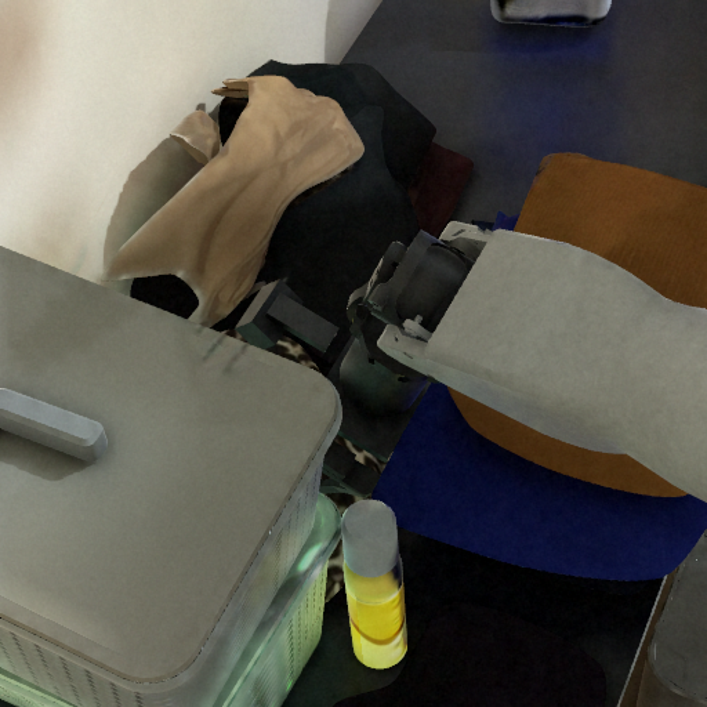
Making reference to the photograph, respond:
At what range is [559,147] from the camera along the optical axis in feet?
4.516

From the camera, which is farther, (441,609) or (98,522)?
(441,609)

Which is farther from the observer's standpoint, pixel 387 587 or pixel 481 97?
pixel 481 97

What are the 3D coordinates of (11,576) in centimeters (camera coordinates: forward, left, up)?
(80.2, 18.4, -12.0)

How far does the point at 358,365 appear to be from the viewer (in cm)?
98.9

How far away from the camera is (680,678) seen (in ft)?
5.121

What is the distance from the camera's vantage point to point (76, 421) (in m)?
0.840

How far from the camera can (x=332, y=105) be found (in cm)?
122.1

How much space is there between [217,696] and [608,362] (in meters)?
0.314

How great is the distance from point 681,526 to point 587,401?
29.1 centimetres

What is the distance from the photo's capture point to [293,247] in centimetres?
118.0

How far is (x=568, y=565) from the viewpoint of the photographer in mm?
1040

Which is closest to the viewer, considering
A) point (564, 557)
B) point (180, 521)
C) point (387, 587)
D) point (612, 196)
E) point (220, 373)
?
point (180, 521)

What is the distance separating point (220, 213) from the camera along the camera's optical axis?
3.763 feet

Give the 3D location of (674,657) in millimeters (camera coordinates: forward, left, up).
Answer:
(1577, -341, -323)

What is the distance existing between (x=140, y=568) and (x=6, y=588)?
0.072 metres

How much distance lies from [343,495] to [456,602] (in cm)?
11.7
